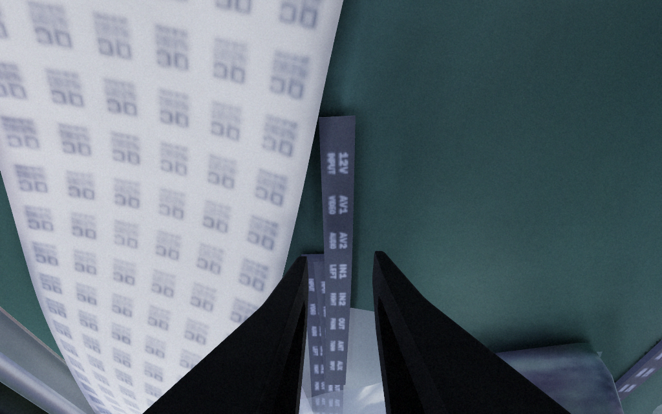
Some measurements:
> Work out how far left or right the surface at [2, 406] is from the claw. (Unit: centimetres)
20 centimetres to the left.
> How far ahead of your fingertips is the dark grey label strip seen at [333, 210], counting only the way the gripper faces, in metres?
0.02 metres.
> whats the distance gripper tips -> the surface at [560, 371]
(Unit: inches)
5 inches.
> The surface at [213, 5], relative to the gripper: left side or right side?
Left.
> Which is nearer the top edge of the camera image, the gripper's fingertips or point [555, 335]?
The gripper's fingertips.
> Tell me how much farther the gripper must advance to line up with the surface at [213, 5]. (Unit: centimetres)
2 centimetres.
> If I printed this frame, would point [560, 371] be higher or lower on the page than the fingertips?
Lower.
